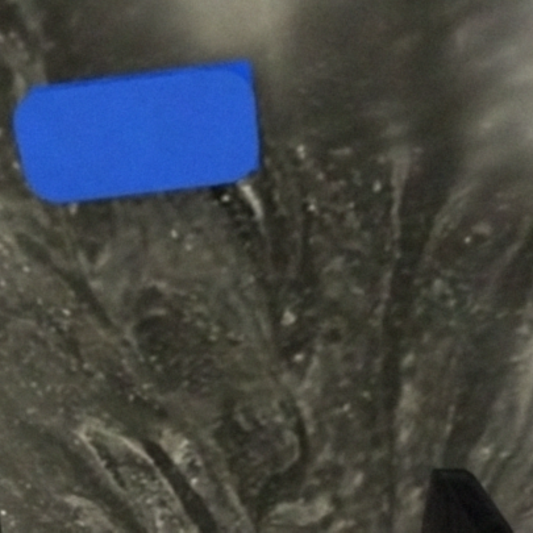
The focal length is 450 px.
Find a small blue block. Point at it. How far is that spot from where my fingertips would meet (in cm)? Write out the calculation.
Where the fingertips would meet: at (209, 450), depth ≈ 10.2 cm
Small blue block: at (62, 165), depth ≈ 11.3 cm
Ahead = object depth − fingertip depth = 11.3 − 10.2 = 1.1 cm
Right of the fingertips ≈ -3.7 cm
Down from the fingertips ≈ -6.6 cm
Distance = √(ahead² + right² + down²) = √(1.1² + (-3.7)² + (-6.6)²) = 7.6 cm
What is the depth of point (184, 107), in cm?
10.9
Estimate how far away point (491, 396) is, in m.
0.203
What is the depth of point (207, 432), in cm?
20.8
